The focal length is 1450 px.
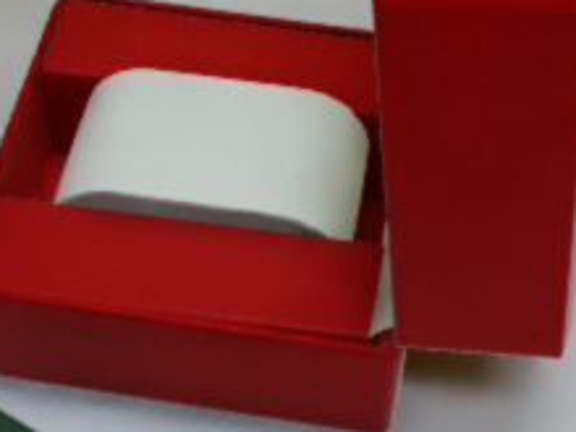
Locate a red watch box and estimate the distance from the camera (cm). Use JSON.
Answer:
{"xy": [496, 263], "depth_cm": 29.3}

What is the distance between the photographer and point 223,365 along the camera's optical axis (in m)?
0.34

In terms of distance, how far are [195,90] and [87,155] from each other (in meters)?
0.03

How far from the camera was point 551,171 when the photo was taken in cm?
27.0

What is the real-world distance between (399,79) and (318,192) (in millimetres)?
95

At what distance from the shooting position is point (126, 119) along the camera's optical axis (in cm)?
36.1

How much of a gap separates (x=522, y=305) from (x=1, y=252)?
12.3cm

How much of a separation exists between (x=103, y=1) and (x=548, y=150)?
0.17 metres

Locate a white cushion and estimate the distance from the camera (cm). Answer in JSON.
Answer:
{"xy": [236, 129], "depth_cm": 36.0}

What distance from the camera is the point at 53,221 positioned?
34.8 cm

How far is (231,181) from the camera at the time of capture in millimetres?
349

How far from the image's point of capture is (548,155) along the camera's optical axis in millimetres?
267

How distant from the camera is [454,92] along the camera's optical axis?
0.850 ft

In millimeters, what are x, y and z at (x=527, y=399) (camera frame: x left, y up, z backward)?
(-60, -46, -366)

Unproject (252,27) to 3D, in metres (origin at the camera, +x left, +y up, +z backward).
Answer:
(0.009, 0.050, -0.391)

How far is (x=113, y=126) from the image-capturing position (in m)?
0.36
